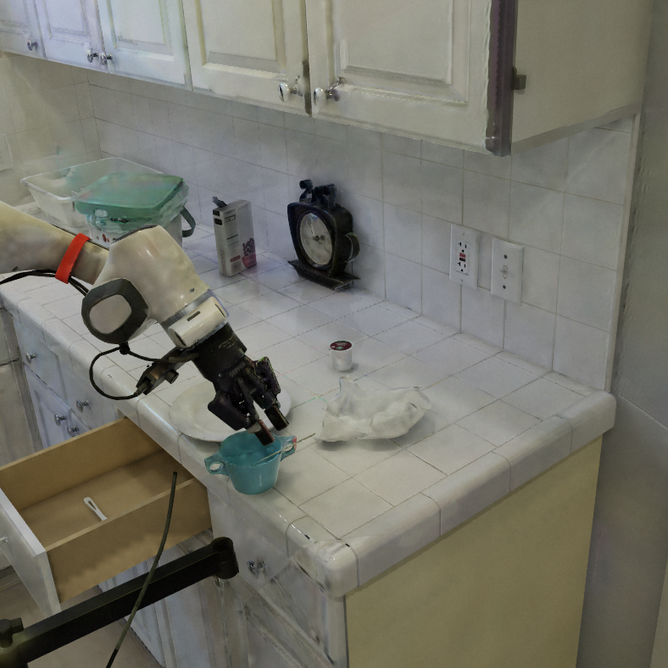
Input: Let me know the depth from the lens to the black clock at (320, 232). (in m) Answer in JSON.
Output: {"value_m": 1.89}
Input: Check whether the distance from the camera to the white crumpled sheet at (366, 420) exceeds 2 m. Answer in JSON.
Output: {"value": false}
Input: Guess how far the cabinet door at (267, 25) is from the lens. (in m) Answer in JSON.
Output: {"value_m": 1.38}
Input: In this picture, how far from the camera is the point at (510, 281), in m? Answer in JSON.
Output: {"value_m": 1.55}
